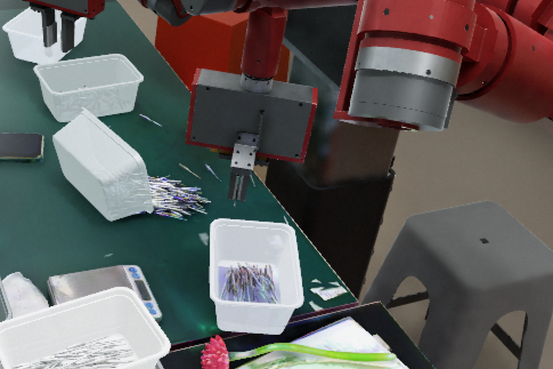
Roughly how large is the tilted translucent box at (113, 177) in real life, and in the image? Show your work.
Real span ~ 18.1 cm
Edges: (64, 127), (149, 213)
Span in pixels = sqrt((149 - 64)**2 + (213 - 127)**2) = 121 px
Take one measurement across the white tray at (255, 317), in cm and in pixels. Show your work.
Real span ~ 11.7 cm
Edges: (209, 276), (300, 276)
Span in pixels = 300 - 209 = 91 px
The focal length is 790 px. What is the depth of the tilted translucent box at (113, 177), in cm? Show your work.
Depth = focal length * real span / span in pixels = 790 * 18.1 / 121 = 118.2 cm
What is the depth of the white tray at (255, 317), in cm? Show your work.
Depth = focal length * real span / span in pixels = 790 * 11.7 / 91 = 101.6 cm
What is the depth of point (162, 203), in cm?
119.5
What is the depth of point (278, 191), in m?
1.380
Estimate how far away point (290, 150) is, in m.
0.972
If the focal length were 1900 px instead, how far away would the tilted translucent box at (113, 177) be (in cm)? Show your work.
Depth = focal length * real span / span in pixels = 1900 * 18.1 / 121 = 284.2 cm
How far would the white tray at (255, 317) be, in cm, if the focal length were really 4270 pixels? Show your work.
Depth = focal length * real span / span in pixels = 4270 * 11.7 / 91 = 549.0 cm
